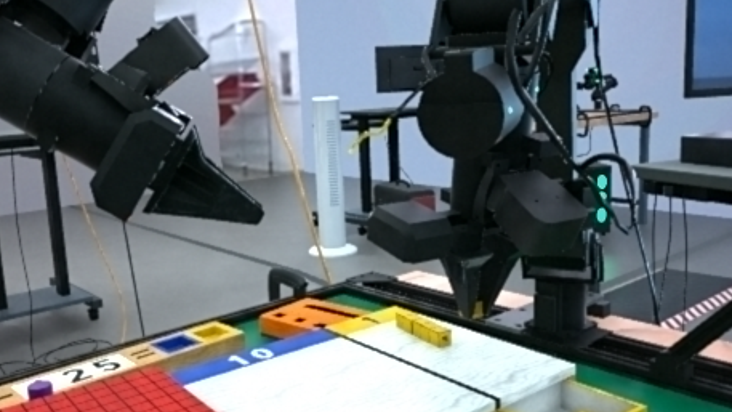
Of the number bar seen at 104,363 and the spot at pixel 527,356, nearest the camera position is the spot at pixel 527,356.
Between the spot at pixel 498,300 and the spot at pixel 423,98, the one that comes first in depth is the spot at pixel 423,98.
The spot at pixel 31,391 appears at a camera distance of 0.505 m.
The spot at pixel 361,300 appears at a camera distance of 1.094 m.
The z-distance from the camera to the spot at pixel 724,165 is 1.256 m.
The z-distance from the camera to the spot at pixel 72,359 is 0.864 m.
